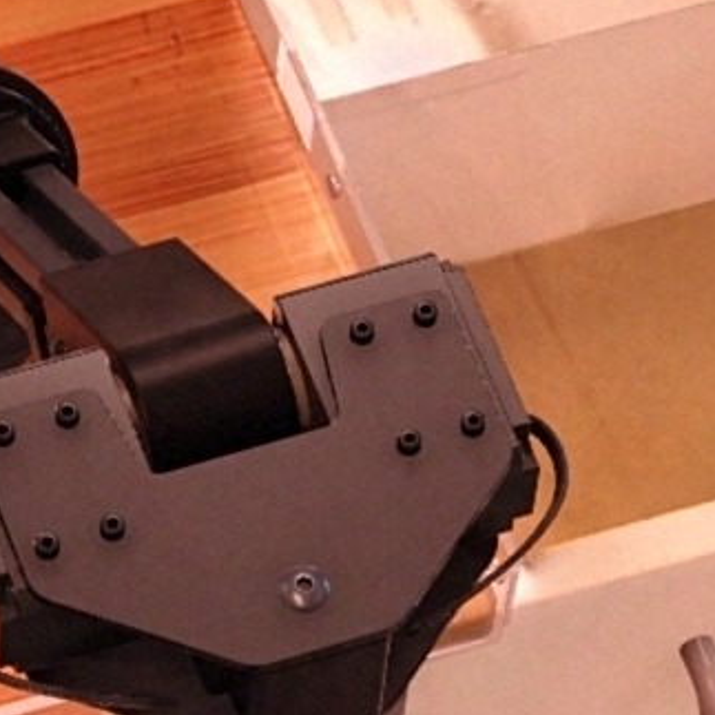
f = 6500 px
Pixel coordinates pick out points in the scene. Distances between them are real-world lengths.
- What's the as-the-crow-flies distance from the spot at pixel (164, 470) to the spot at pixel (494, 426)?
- Approximately 59 millimeters.
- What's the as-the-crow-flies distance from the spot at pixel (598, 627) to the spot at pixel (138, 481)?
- Approximately 610 millimeters.
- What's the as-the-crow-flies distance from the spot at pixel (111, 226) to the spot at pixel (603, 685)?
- Approximately 548 millimeters.
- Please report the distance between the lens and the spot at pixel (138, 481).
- Approximately 1135 millimeters.
